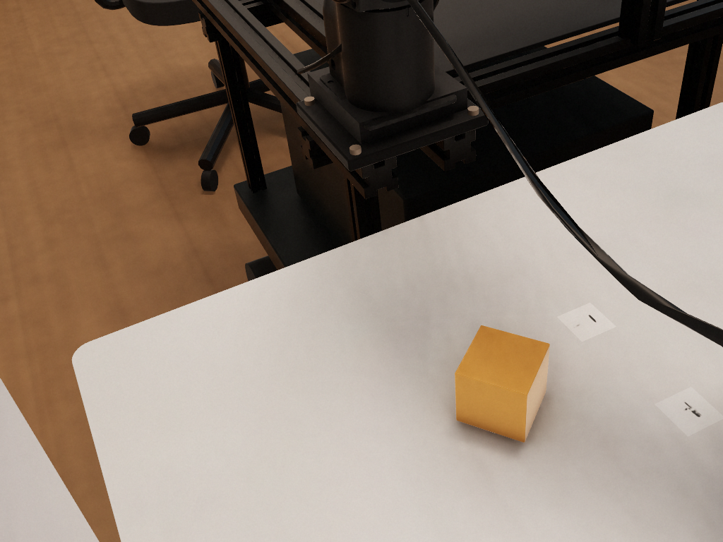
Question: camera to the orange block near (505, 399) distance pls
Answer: 411mm

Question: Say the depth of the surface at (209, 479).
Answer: 429mm

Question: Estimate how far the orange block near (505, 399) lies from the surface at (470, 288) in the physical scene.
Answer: 129mm

